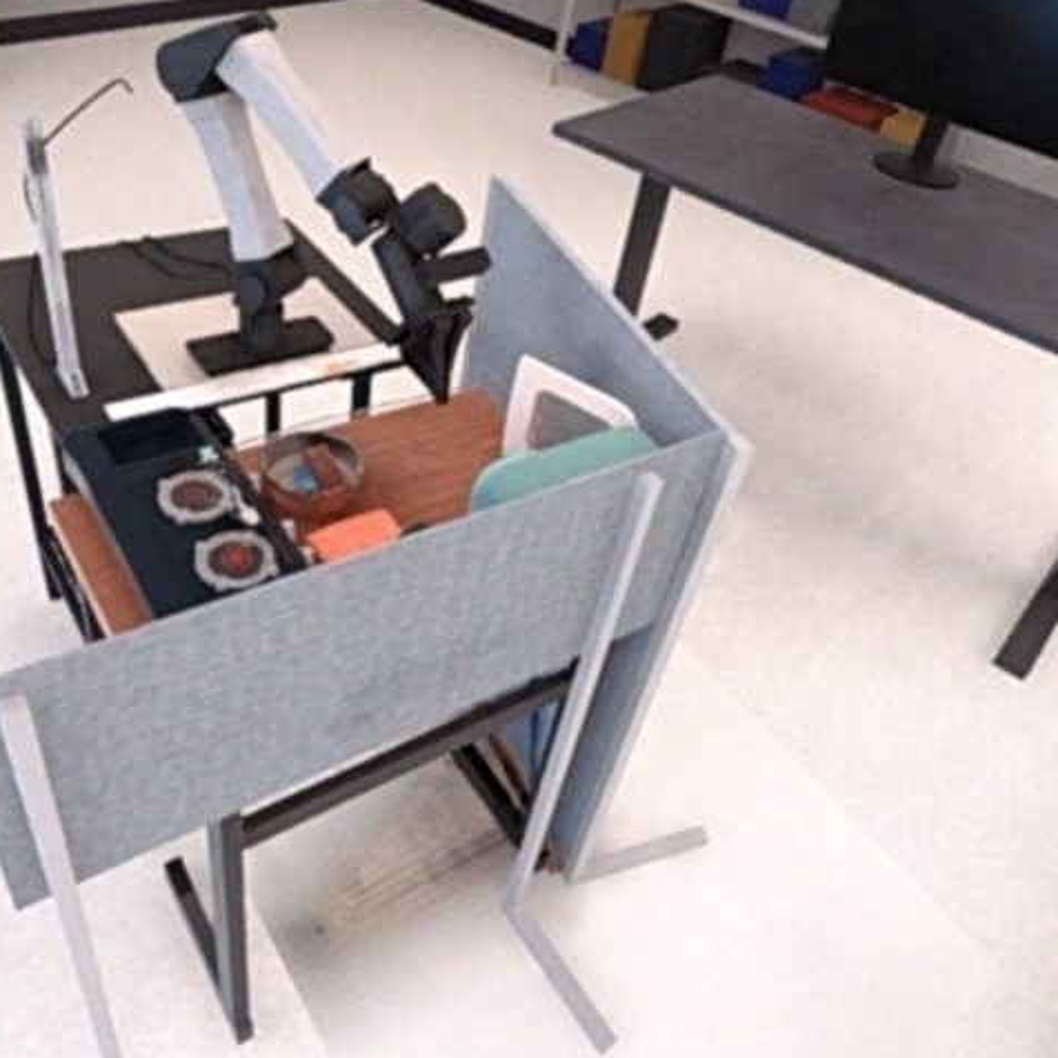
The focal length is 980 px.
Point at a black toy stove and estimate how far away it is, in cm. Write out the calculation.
Pixel: (185, 485)
Opposite edges: (107, 544), (243, 471)
Size in the image = sqrt((243 - 107)^2 + (544 - 471)^2) = 154 px
Physical size ≈ 16.8 cm
Distance = focal length * physical size / size in the image = 980 * 16.8 / 154 = 106.9 cm
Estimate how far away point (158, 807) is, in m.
0.878
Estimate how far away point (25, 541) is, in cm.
203.1
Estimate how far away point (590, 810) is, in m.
1.482
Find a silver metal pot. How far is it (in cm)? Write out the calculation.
Pixel: (281, 472)
Opposite edges: (265, 473), (362, 473)
Size in the image = 362 - 265 = 97 px
Physical size ≈ 11.5 cm
Distance = focal length * physical size / size in the image = 980 * 11.5 / 97 = 116.2 cm
